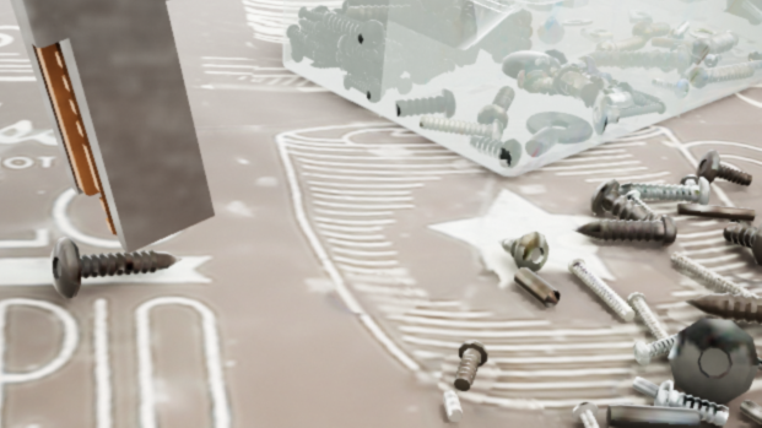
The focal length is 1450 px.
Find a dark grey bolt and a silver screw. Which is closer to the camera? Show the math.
Dark grey bolt: pixel (717, 355), depth ≈ 23.4 cm
Silver screw: pixel (666, 190), depth ≈ 29.6 cm
Depths: 23.4 < 29.6
Closer: dark grey bolt
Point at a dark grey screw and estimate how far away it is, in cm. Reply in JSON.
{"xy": [63, 264], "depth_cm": 24.9}
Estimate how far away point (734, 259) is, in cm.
28.0
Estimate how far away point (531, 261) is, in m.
0.267
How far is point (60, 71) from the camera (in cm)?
23.1
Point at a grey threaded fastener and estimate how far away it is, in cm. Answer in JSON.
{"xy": [611, 204], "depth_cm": 28.9}
